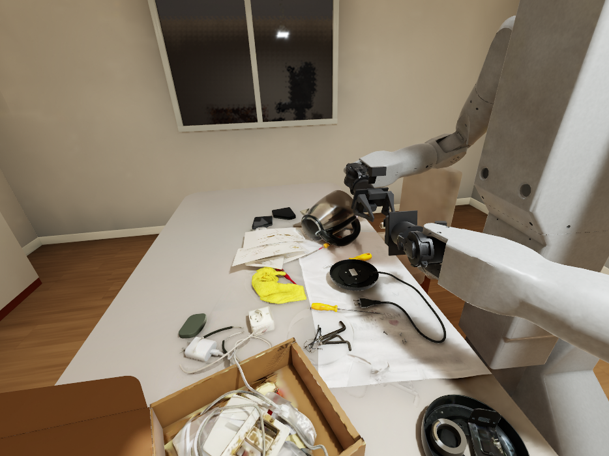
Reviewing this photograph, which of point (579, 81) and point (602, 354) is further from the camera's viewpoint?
point (579, 81)

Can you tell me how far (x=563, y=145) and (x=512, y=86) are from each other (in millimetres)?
162

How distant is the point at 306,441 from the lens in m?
0.450

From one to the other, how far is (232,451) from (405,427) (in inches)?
11.53

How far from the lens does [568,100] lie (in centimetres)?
43.1

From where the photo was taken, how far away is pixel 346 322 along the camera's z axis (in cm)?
70.2

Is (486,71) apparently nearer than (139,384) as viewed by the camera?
No

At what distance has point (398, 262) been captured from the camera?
3.066ft

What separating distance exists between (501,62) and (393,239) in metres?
0.511

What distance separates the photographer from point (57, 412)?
0.412 meters

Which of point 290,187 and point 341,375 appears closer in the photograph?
point 341,375

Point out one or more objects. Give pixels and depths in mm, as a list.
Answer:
- white charger (197, 351): 616 mm
- plastic bag (187, 434): 478 mm
- yellow cloth (291, 292): 805 mm
- white stained switch plate (246, 449): 436 mm

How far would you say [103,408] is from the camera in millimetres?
439

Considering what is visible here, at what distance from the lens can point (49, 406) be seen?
414 mm

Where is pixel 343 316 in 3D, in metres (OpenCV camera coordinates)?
(0.102, 0.234, 0.721)

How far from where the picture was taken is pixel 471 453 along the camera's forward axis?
44.0 centimetres

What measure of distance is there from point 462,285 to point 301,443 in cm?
37.6

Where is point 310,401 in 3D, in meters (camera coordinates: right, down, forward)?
(0.011, 0.333, 0.525)
